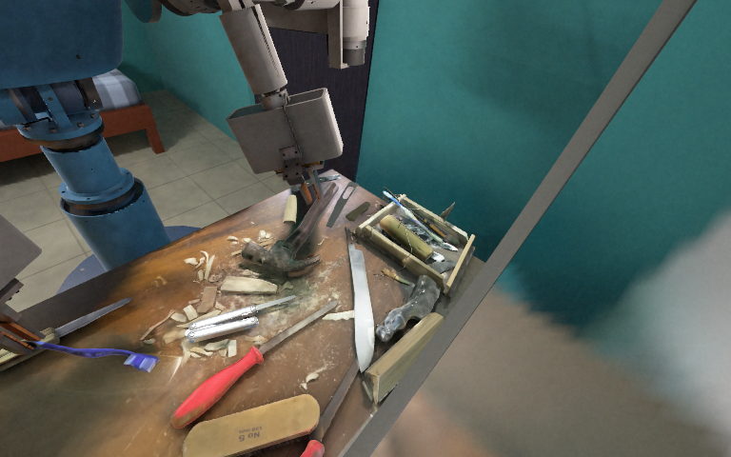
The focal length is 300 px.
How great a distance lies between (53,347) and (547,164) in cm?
107.4

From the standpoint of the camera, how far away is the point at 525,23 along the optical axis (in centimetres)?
75.8

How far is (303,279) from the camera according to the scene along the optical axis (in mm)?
528

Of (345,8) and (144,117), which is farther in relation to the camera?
(144,117)

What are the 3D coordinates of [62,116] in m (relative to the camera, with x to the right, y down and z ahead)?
(-0.557, -0.205, 0.549)

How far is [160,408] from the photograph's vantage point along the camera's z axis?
366mm

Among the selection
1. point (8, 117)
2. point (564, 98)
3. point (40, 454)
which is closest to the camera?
point (40, 454)

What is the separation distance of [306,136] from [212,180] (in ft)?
5.462

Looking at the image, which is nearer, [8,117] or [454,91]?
[8,117]

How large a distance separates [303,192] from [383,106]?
82.0 centimetres

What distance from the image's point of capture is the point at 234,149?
2.104m

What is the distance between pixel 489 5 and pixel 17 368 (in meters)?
1.162

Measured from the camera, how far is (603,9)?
0.657 meters

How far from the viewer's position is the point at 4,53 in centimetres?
40.7

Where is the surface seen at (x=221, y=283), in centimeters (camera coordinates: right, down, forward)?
(-24.2, 9.2, 50.2)

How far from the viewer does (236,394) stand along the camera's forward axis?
387mm

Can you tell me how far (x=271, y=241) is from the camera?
57.8 centimetres
